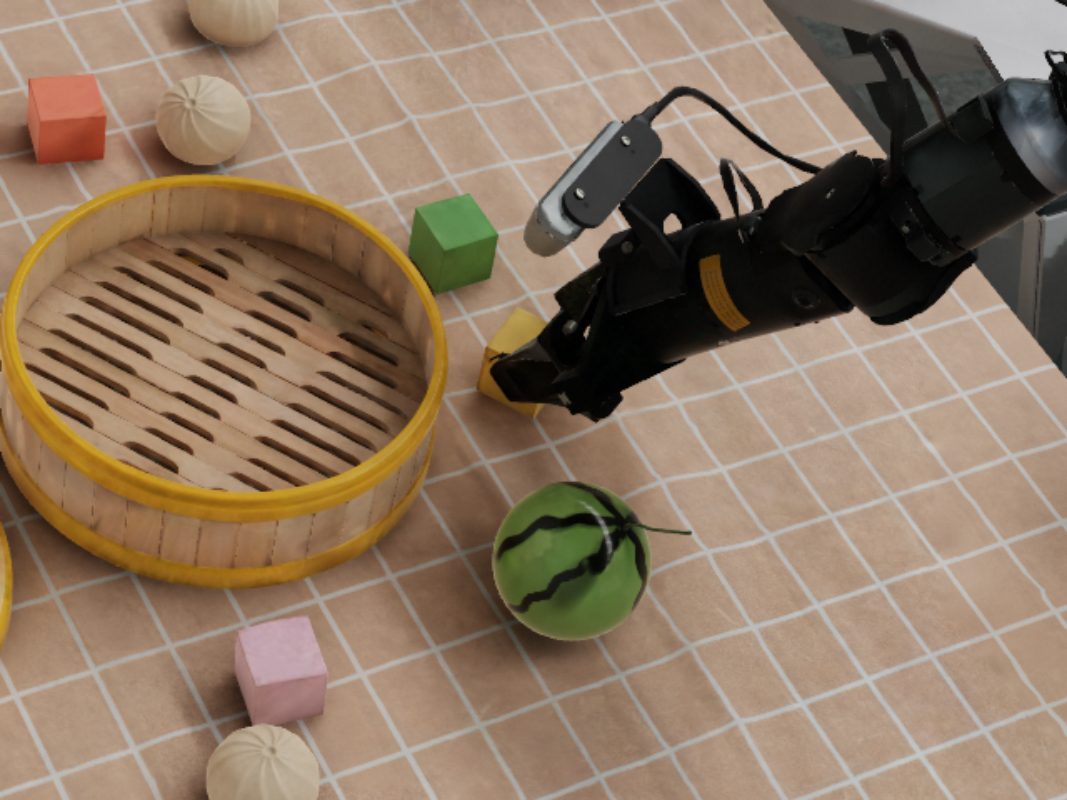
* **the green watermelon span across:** 8 cm.
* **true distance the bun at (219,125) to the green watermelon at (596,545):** 36 cm.
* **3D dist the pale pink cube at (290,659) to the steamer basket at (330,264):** 26 cm.
